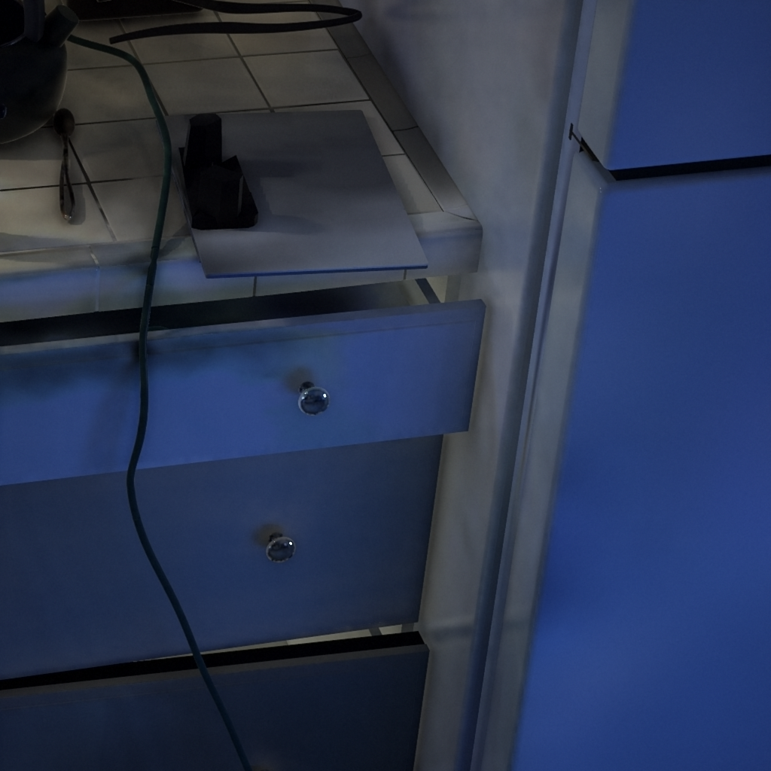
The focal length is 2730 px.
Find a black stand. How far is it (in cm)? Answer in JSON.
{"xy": [202, 175], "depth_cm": 259.7}
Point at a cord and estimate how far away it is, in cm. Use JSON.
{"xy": [153, 561], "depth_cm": 268.0}
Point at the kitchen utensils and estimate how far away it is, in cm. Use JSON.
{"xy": [65, 130], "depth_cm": 273.5}
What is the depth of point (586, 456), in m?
2.594
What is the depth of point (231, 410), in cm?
264.3
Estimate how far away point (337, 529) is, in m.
2.868
